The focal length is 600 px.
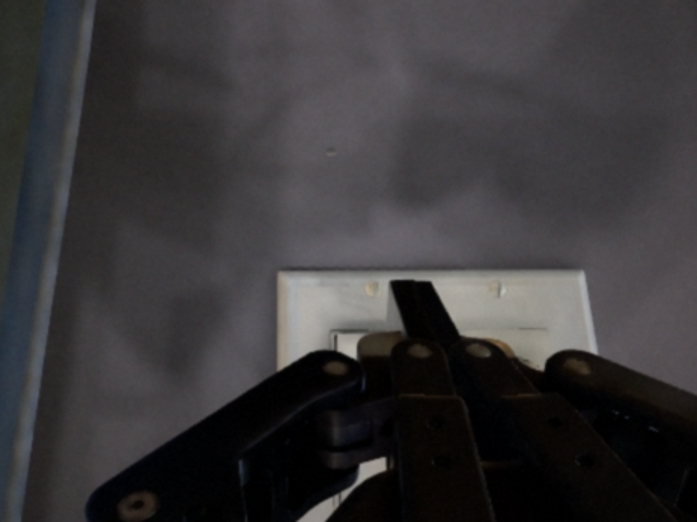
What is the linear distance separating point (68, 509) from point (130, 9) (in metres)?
0.20

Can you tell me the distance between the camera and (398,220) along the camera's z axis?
23.3 cm

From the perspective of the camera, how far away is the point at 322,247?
0.23 m

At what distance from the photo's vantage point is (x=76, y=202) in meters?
0.22

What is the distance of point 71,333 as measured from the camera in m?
0.21

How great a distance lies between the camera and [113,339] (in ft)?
0.68

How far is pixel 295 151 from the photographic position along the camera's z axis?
0.24 metres

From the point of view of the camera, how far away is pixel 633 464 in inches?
4.84

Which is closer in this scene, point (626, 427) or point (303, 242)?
point (626, 427)

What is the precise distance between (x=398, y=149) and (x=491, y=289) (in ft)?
0.22

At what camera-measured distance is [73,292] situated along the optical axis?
21.2 centimetres

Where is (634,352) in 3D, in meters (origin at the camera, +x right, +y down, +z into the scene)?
(0.103, 0.033, 0.225)

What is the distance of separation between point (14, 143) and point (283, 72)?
11.1 cm

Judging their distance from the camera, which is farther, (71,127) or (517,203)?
(517,203)

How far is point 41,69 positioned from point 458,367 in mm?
134

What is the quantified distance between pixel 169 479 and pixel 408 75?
208mm

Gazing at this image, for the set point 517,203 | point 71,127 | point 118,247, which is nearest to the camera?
point 71,127

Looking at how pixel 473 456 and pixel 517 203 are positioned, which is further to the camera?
pixel 517 203

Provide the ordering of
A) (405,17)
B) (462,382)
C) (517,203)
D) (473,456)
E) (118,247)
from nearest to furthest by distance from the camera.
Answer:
(473,456)
(462,382)
(118,247)
(517,203)
(405,17)

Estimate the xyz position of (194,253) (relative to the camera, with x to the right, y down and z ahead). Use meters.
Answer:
(-0.058, -0.003, 0.221)

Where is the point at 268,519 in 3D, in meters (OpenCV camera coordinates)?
(-0.014, 0.047, 0.106)

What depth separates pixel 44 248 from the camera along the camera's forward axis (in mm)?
136

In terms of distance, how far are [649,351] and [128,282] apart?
193 mm
